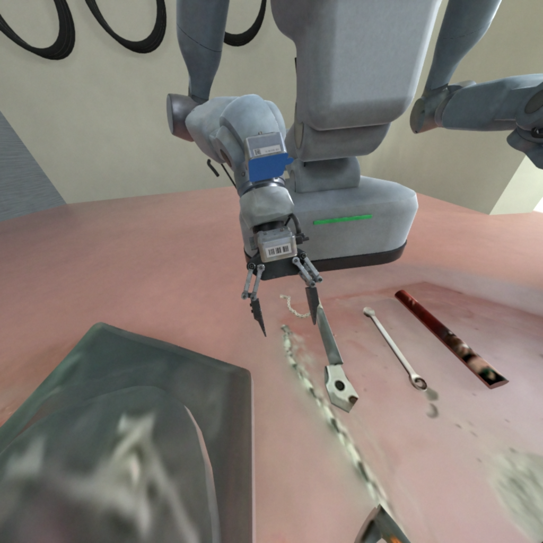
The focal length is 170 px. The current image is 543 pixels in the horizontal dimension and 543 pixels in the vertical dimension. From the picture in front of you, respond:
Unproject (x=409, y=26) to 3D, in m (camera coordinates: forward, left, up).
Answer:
(0.270, -0.214, 0.381)

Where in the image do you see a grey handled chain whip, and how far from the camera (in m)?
(339,390), 0.316 m

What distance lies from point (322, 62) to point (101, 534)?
2.276 ft

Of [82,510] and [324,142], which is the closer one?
[82,510]

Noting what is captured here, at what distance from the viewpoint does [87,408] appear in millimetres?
299

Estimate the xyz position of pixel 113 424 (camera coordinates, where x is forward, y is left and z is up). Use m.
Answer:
(0.273, 0.247, -0.240)

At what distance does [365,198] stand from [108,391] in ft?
2.40

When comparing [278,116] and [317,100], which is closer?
[278,116]

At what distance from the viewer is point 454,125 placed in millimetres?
389

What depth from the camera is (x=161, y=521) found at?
0.633 feet

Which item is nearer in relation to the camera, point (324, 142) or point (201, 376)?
point (201, 376)

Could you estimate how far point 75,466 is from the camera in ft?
0.78

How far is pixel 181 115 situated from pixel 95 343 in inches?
23.60

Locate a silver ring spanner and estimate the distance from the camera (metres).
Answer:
[406,366], 0.339 metres

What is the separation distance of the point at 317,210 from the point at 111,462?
0.58 meters

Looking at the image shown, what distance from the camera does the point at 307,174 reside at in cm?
50.8

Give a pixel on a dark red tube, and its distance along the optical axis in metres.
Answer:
(472, 360), 0.318 metres

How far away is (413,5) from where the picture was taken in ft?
0.85

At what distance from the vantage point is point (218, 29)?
333 millimetres

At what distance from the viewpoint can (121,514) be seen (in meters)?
0.20
